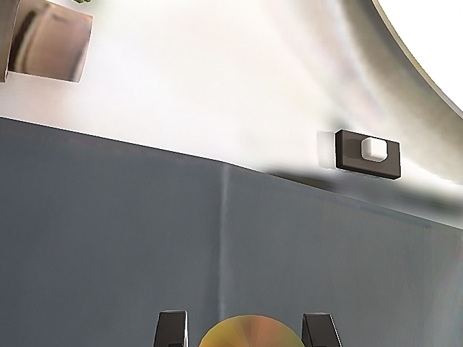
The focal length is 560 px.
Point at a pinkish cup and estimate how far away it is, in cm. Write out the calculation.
Pixel: (65, 32)
Edge pixels: (43, 76), (57, 4)
Size in the image = √((57 - 43)² + (76 - 4)²) = 73 px
True size ≈ 5.3 cm
Depth = focal length · true size / size in the image = 560 · 5.3 / 73 = 40.7 cm
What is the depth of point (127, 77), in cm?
48.6
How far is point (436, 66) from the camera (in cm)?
57.6
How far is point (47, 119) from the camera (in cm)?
44.5
